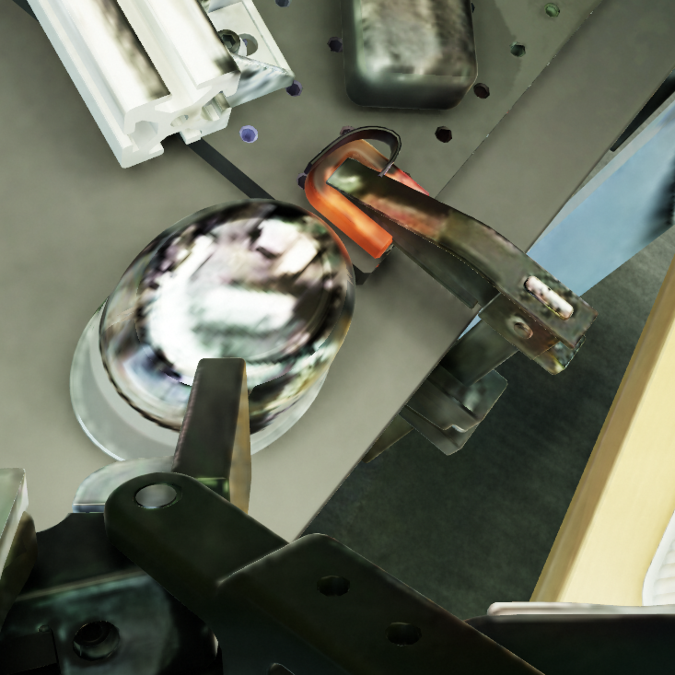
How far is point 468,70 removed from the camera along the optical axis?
1.136ft

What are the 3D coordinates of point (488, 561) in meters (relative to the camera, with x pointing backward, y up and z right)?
(-1.206, -0.268, 0.181)

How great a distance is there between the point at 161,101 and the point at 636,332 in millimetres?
1138

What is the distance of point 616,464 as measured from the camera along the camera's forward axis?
1.537ft

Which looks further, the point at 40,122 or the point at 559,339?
the point at 40,122

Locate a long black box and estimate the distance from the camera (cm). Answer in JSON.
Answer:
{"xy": [422, 6], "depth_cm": 34.8}

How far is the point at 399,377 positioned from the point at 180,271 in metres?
0.102

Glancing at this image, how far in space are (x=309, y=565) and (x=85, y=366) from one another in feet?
0.737

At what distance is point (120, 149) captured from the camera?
12.79 inches

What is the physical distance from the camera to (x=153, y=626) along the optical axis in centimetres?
11.3

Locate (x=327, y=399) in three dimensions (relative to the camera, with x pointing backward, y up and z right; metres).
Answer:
(-0.342, -0.021, -0.003)

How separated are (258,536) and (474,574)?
1135 mm

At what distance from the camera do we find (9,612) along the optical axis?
106mm

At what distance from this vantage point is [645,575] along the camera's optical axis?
0.452 m

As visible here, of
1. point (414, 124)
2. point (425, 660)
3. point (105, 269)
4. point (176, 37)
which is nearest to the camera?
point (425, 660)

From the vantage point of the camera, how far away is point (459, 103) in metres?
0.364

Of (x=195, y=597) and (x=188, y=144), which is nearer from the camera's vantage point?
(x=195, y=597)

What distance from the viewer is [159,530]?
10.7 cm
